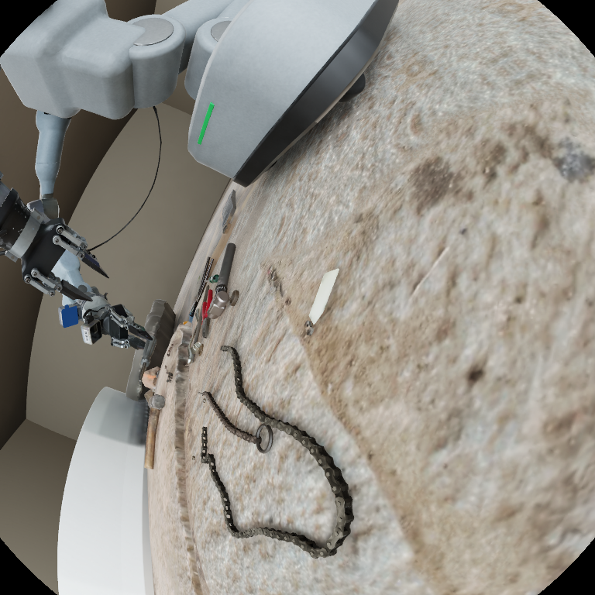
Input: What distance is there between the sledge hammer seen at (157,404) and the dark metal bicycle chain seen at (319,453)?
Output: About 27.7in, straight-line.
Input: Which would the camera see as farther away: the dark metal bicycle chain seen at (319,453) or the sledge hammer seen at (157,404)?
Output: I think the sledge hammer.
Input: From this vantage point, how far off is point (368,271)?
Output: It's about 8.6in away.
